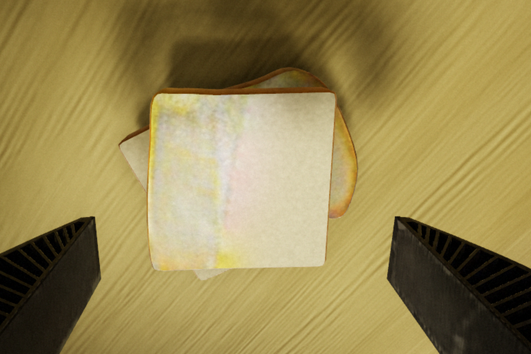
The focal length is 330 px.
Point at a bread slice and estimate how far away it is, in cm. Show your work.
Position in the image: (219, 181)
Endpoints: (147, 179), (331, 178)
Span in the image = √((331 - 147)² + (179 - 178)²) = 184 px
Actual span ≈ 9.1 cm
Distance = focal length × actual span / span in the image = 330 × 9.1 / 184 = 16.3 cm
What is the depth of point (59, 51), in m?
0.189
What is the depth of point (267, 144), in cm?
15.8
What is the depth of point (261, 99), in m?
0.152
